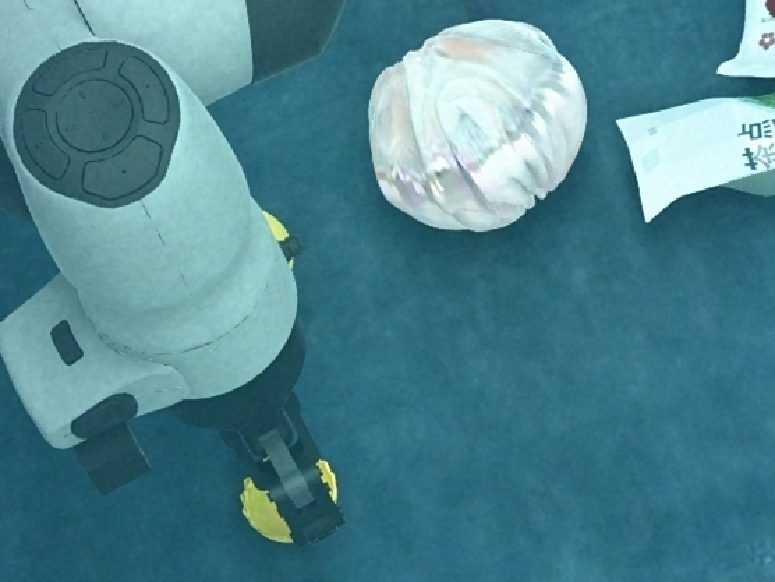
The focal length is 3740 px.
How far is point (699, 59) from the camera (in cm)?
193.0
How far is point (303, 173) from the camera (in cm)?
193.9
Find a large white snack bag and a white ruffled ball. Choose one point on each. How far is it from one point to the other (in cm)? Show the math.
Large white snack bag: at (770, 133), depth ≈ 183.5 cm
White ruffled ball: at (439, 161), depth ≈ 182.8 cm
Difference across the image ≈ 16.3 cm
Depth difference = 183.5 - 182.8 = 0.7 cm
Straight-line distance = √(difference across the image² + depth difference²) = √(16.3² + 0.7²) = 16.3 cm
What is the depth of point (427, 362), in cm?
187.3
